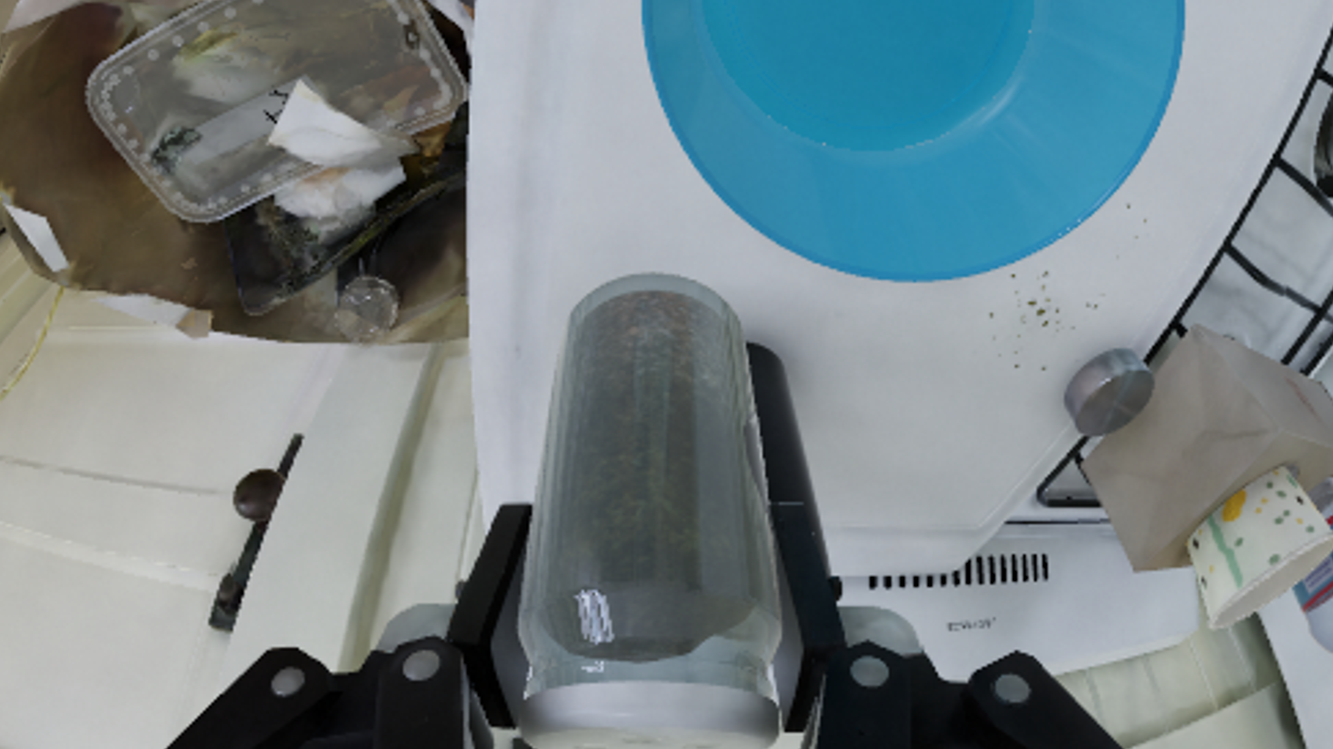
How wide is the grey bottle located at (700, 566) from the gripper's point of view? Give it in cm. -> I'd estimate 3.8cm.
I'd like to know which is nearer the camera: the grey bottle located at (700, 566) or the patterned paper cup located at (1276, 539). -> I'd say the grey bottle.
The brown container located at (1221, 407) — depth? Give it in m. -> Approximately 0.205m.
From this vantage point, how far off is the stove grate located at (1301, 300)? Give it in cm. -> Estimated at 21.9cm.
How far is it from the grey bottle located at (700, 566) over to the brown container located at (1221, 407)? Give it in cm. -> approx 28.5cm
